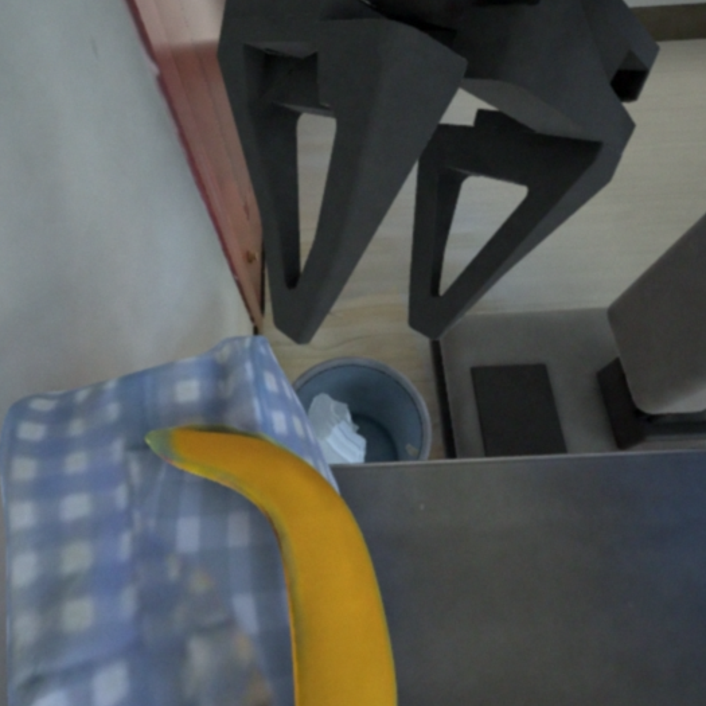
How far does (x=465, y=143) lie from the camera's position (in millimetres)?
168

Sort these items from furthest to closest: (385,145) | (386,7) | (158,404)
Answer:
(158,404), (386,7), (385,145)

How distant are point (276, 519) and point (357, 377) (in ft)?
2.563

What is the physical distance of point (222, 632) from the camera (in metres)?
0.163

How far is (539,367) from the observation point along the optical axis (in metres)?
0.959

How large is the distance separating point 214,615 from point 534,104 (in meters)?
0.185

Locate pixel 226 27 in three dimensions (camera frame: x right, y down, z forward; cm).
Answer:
(-3.1, -8.0, 11.5)

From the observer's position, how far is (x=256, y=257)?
108.8 centimetres

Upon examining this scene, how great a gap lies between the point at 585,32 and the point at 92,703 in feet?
0.774

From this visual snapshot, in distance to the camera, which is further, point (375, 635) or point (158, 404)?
point (158, 404)

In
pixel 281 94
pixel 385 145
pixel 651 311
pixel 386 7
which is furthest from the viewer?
pixel 651 311

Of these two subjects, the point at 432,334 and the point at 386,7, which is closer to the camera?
the point at 386,7

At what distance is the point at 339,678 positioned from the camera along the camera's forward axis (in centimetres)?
13.7

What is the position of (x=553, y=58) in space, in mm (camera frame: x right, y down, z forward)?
(44, -65, 108)

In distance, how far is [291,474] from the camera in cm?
17.0

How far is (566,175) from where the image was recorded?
0.144m

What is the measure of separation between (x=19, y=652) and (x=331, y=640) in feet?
0.355

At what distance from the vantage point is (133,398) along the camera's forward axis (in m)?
0.206

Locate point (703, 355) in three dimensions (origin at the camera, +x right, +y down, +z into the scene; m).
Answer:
(0.375, 0.003, 0.532)

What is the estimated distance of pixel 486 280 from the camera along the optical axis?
162 millimetres

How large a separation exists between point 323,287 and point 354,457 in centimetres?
89.1

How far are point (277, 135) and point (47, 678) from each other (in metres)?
0.183
